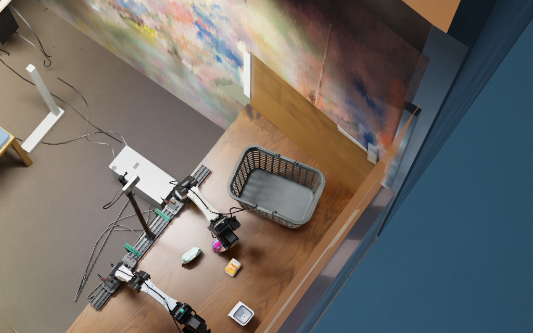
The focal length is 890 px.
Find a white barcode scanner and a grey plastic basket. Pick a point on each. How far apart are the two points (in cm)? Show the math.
White barcode scanner: at (241, 313), depth: about 435.4 cm
Grey plastic basket: at (259, 190), depth: about 457.3 cm
Offset across the image: about 60.2 cm
Depth offset = 457.3 - 435.4 = 21.9 cm
Distance = sqrt(offset across the image^2 + depth offset^2) = sqrt(60.2^2 + 21.9^2) = 64.1 cm
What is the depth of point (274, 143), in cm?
468.5
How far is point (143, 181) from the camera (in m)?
5.138
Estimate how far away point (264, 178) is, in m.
4.593
